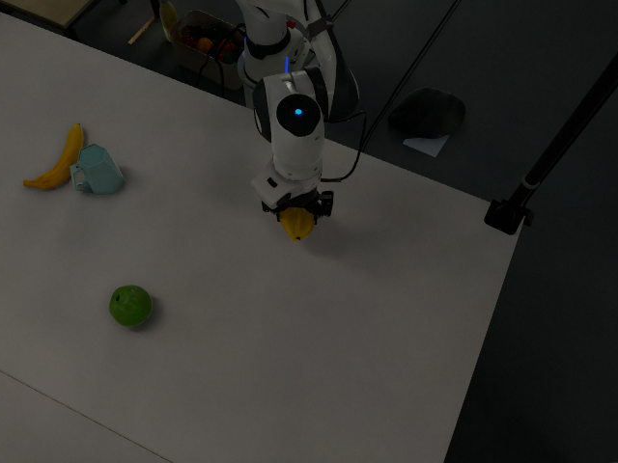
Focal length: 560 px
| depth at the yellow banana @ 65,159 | 1.30 meters |
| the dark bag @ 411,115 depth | 2.29 meters |
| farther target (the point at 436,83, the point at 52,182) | the point at 436,83 |
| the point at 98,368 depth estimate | 1.11 meters |
